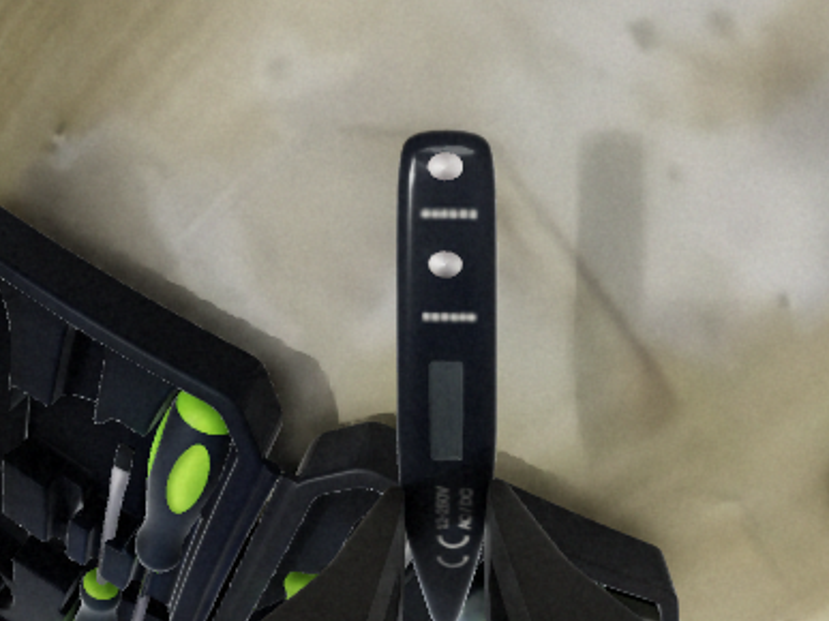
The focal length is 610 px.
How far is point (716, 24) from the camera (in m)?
0.143
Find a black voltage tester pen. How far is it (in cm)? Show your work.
Position in the image: (446, 467)
Opposite edges: (396, 405), (496, 405)
Apparent span = 496 - 396 = 100 px
Actual span ~ 1.6 cm
Distance from the camera = focal length * actual span / apparent span = 610 * 1.6 / 100 = 9.8 cm
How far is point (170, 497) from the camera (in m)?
0.178
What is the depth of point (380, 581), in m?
0.072
